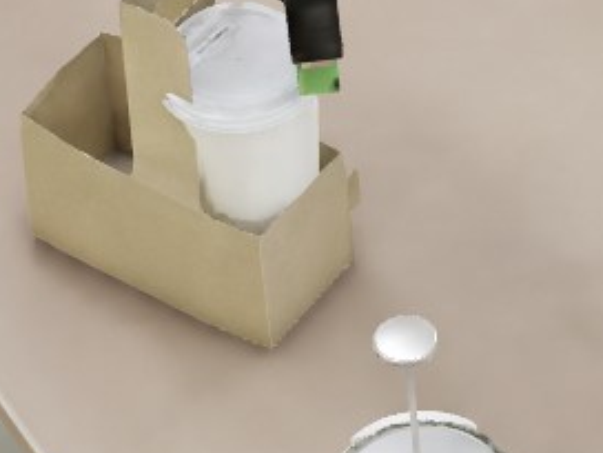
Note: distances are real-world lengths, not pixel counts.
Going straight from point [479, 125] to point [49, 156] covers 0.3 m.
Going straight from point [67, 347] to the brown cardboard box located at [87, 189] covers 0.1 m.
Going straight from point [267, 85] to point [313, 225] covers 0.1 m.
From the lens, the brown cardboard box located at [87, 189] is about 2.9 m away.
